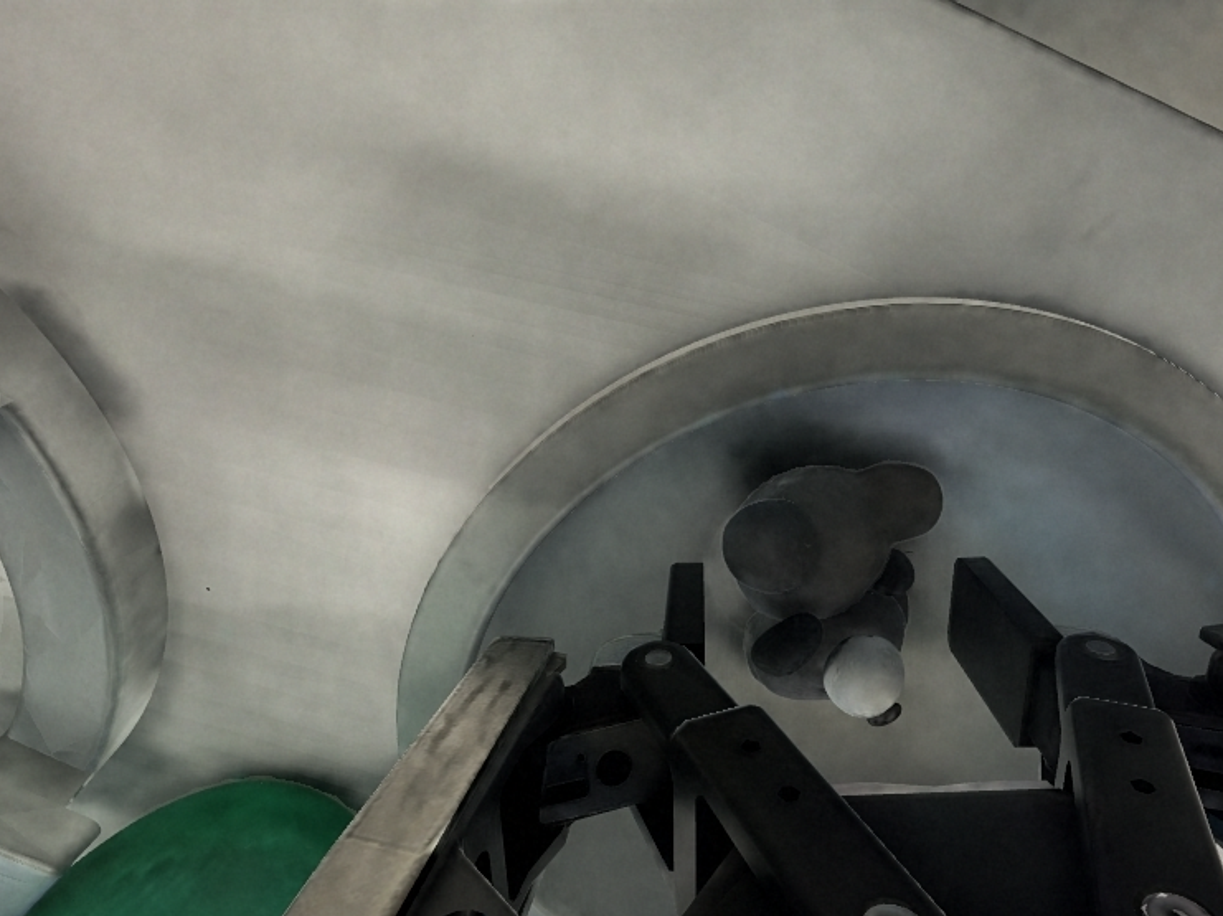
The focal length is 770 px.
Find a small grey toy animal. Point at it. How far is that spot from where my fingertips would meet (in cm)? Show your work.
Where the fingertips would meet: pixel (823, 591), depth ≈ 17.0 cm
Small grey toy animal: pixel (832, 527), depth ≈ 16.0 cm
Ahead = object depth - fingertip depth = 16.0 - 17.0 = -1.0 cm
Right of the fingertips ≈ 0.1 cm
Down from the fingertips ≈ -1.5 cm
Distance = √(ahead² + right² + down²) = √((-1.0)² + 0.1² + (-1.5)²) = 1.8 cm
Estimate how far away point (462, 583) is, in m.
0.119
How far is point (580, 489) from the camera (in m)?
0.114
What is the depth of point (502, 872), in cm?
9.7
